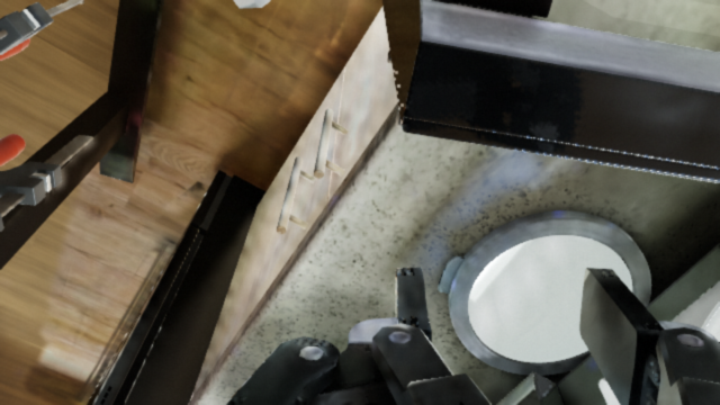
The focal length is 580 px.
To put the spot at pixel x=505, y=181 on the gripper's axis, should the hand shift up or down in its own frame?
down
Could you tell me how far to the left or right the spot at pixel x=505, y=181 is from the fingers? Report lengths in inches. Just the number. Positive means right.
3
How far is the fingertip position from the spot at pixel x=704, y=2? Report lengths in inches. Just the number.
10
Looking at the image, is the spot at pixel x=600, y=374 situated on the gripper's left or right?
right
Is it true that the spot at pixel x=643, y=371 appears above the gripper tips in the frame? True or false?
false
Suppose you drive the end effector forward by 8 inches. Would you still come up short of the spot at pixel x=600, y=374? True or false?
true
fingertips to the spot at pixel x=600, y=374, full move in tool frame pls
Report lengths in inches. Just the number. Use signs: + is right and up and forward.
(7, -9, 13)
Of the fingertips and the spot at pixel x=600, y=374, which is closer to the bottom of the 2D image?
the spot at pixel x=600, y=374
